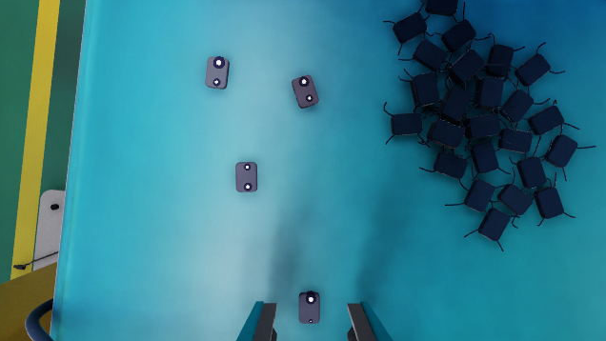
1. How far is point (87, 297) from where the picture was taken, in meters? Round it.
0.21 m
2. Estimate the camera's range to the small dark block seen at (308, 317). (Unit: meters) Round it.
0.21 m
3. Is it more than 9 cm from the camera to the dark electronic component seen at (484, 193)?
Yes
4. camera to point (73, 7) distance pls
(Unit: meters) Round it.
0.94 m
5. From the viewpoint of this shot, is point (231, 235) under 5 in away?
No
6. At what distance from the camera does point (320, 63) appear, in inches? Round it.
8 in
